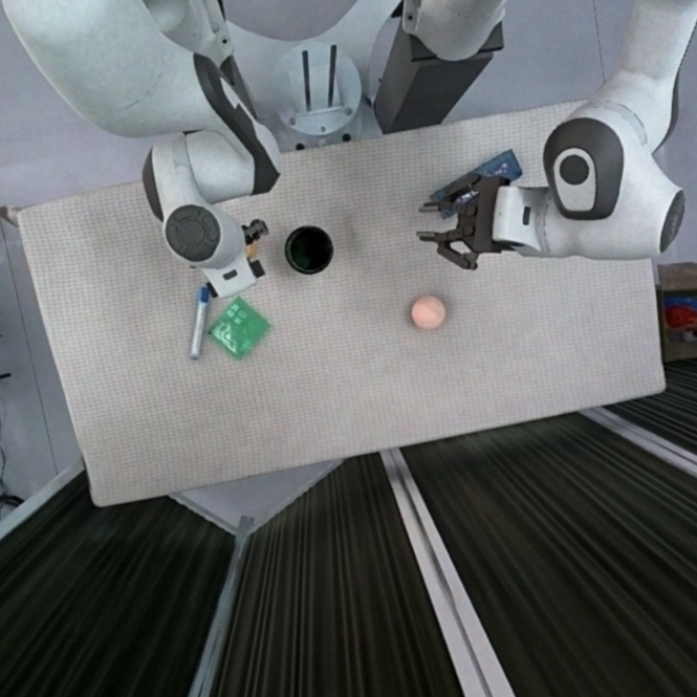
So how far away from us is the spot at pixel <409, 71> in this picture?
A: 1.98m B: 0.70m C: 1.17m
C
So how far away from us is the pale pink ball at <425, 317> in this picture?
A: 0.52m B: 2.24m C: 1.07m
C
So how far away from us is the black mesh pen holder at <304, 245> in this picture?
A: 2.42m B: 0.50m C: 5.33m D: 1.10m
D
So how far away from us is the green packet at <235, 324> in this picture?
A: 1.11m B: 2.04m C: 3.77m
A
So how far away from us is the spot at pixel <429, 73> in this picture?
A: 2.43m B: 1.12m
B
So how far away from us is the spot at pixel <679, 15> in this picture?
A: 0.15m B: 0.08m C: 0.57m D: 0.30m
C
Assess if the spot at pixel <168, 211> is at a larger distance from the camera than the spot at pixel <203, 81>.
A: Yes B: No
A
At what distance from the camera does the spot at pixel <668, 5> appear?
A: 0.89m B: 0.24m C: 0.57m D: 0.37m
C
